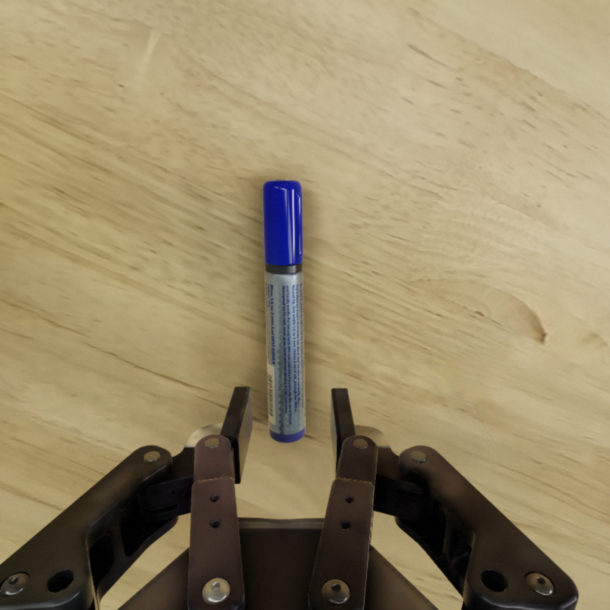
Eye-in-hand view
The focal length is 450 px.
The camera is separated from the marker at pixel [287, 388] by 21.2 centimeters.
Width-wise, the marker at pixel [287, 388] comes in at 1.8 centimeters.
